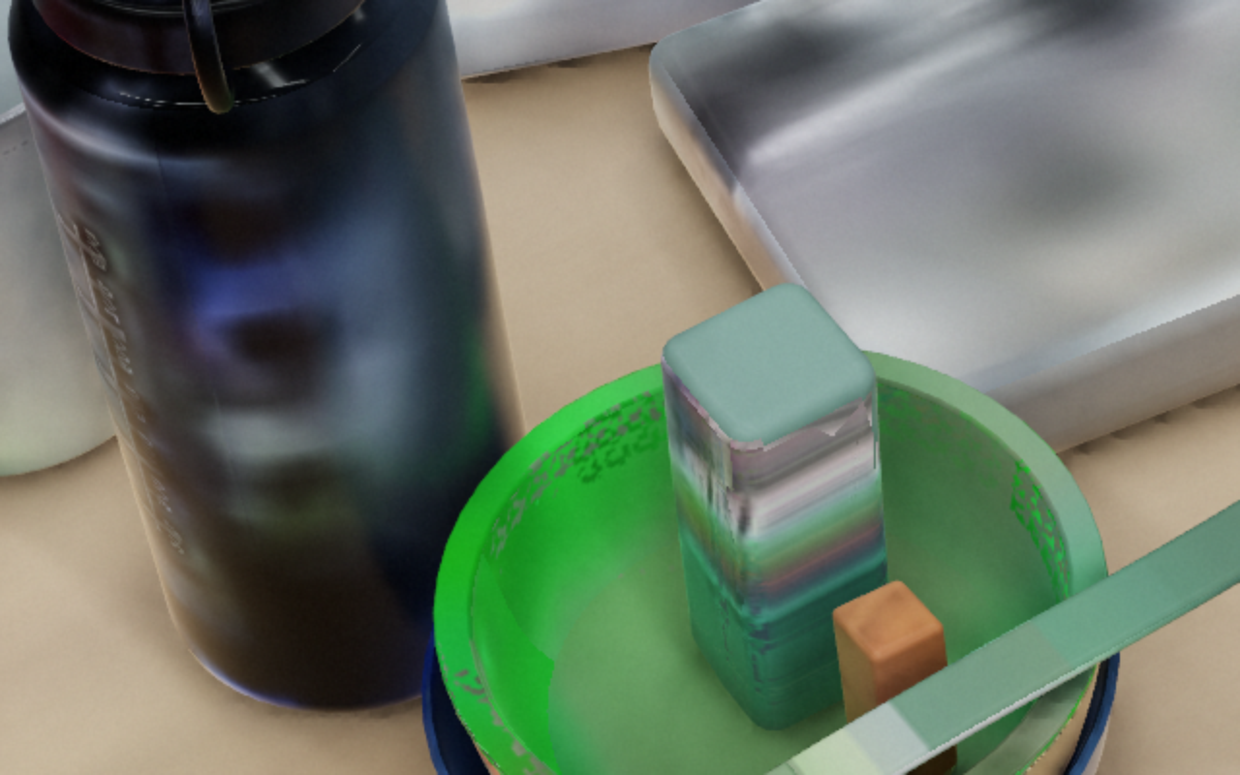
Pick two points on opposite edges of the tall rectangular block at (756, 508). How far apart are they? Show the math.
Actual size ≈ 4.6 cm
Edge pixels: (676, 516), (883, 497)
Size in the image = √((883 − 676)² + (516 − 497)²) = 208 px
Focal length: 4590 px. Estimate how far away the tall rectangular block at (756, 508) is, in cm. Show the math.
Depth = focal length × actual size ÷ size in the image = 4590 × 4.6 ÷ 208 = 101.5 cm
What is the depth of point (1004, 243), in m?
1.074
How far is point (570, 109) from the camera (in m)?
1.172
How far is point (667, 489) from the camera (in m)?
1.030
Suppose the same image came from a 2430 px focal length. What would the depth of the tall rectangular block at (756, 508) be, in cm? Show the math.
Depth = focal length × actual size ÷ size in the image = 2430 × 4.6 ÷ 208 = 53.7 cm
